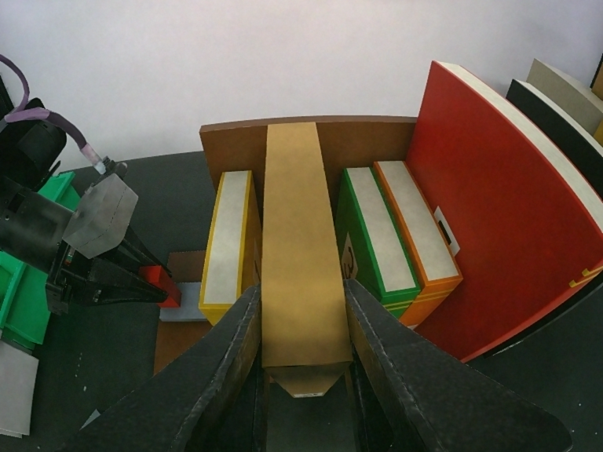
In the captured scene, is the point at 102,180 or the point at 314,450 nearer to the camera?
the point at 102,180

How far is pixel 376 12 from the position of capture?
0.292 metres

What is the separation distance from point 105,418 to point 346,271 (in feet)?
0.715

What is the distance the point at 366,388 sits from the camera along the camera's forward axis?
2.84 inches

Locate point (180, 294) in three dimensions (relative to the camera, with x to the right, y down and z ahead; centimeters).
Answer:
(-12.0, 6.8, 25.3)

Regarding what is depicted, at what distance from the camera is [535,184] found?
88 millimetres

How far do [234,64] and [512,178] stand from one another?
37.6 centimetres

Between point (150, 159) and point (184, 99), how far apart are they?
13.3 cm

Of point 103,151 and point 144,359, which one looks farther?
point 103,151

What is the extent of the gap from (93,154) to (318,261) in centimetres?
16.2

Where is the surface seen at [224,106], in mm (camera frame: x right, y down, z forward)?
(-121, -187, 399)

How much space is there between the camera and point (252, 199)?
0.683ft

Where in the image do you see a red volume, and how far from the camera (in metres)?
(491,227), 0.121 metres

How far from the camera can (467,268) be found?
0.143 meters

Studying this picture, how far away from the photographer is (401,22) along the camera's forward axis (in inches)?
11.82

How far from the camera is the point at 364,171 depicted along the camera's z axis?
8.50 inches

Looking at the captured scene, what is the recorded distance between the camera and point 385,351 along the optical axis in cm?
4.8
